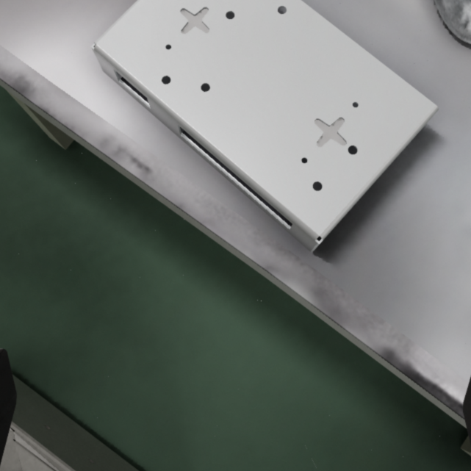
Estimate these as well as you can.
What is the depth value of the white metal casing near (283, 77)?

roughly 0.258 m

how much do we translate the arm in the plane normal to the approach direction to target the white metal casing near (283, 77)

right 0.020 m, then up 0.009 m

tool tip to the spot at (149, 13), distance please

roughly 0.199 m

